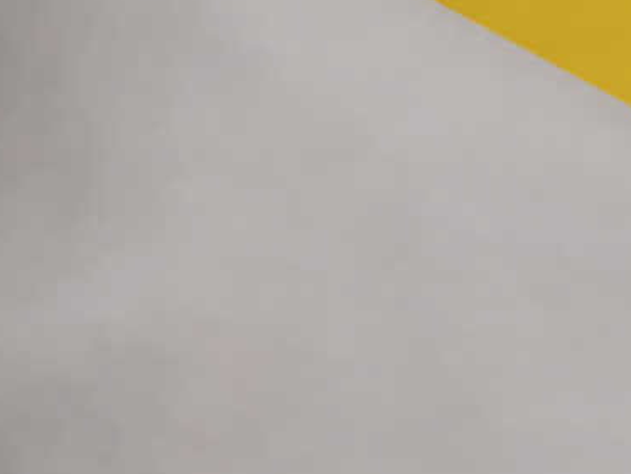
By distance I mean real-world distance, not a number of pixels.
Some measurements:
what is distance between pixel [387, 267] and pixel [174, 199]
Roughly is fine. ~0.03 metres
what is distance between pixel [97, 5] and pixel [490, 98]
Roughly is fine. ~0.06 metres
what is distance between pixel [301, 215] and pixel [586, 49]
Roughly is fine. ~0.05 metres
